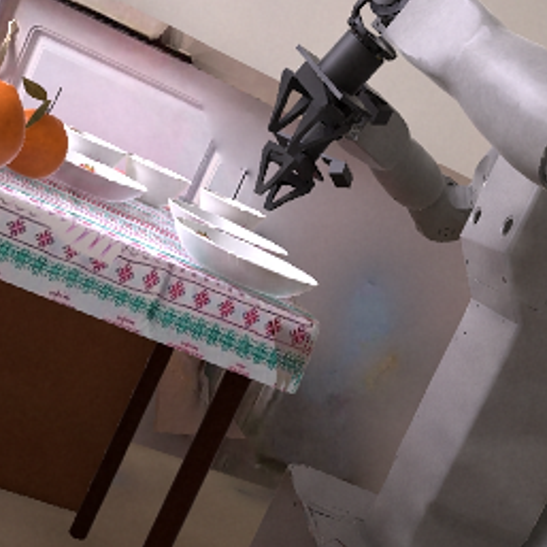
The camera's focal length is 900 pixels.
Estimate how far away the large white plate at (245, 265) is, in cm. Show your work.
Real size ~ 15.3 cm
Edge pixels: (176, 231), (302, 293)
Size in pixels = sqrt((302 - 176)**2 + (293 - 231)**2) = 140 px
Distance from the camera = focal length * real size / size in pixels = 900 * 15.3 / 140 = 98.4 cm
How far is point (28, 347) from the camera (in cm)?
148.1
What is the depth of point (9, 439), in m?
1.50
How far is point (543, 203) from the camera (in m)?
1.16
